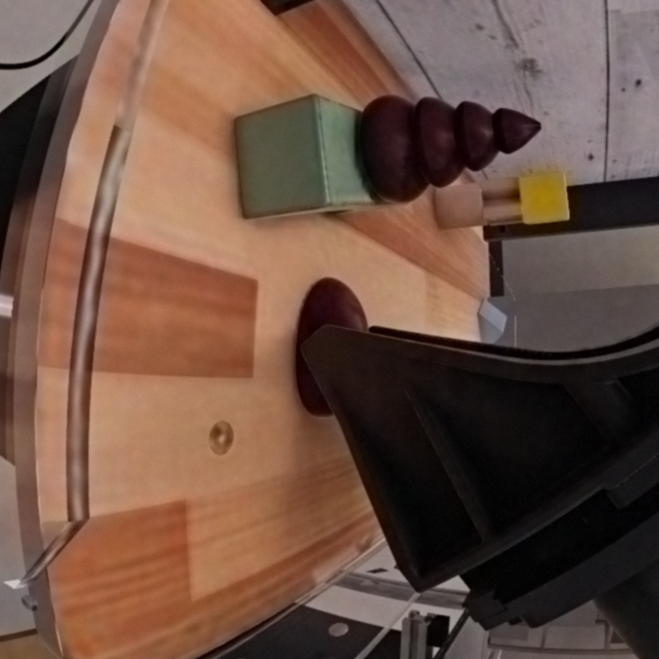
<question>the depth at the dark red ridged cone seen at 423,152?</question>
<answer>4.6 in</answer>
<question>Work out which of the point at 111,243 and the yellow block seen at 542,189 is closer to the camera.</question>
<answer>the point at 111,243</answer>
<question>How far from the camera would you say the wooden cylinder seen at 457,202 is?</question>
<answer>10.7 in</answer>
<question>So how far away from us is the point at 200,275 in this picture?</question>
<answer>4.5 in</answer>
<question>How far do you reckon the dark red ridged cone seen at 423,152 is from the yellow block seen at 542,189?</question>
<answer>6.6 in</answer>
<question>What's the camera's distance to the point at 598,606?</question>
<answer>4.0 in</answer>
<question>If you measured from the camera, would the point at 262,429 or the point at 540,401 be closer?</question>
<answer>the point at 540,401</answer>
